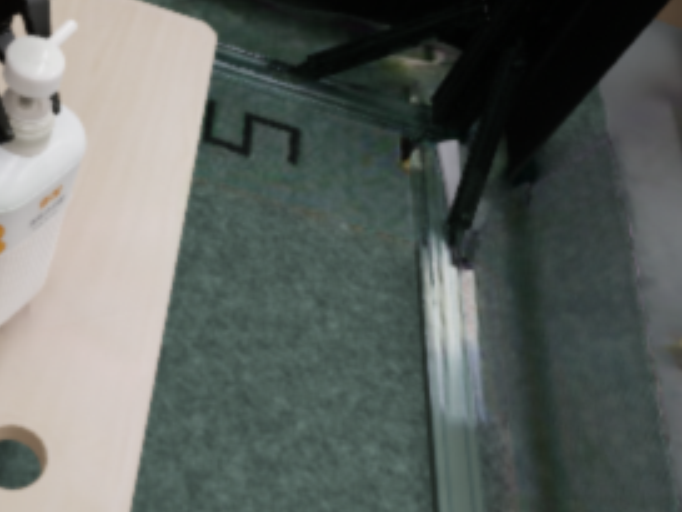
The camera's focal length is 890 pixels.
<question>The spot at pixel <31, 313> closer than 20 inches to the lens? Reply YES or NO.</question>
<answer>NO</answer>
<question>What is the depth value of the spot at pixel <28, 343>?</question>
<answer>25.5 inches</answer>
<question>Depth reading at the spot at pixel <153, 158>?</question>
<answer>32.0 inches</answer>
